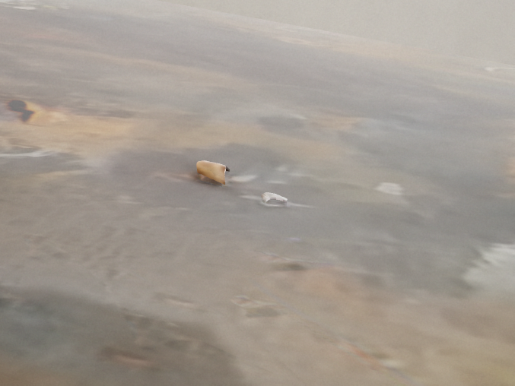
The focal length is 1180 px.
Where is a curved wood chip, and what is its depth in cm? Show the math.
Pixel: (218, 176)
Endpoints: (197, 163), (224, 174)
Size in the image = √((224 − 197)² + (174 − 163)²) = 29 px
Real size ≈ 1.0 cm
Distance = focal length × real size ÷ size in the image = 1180 × 1.0 ÷ 29 = 40.7 cm
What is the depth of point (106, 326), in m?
0.261
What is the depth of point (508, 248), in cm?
36.9
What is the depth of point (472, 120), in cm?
57.8
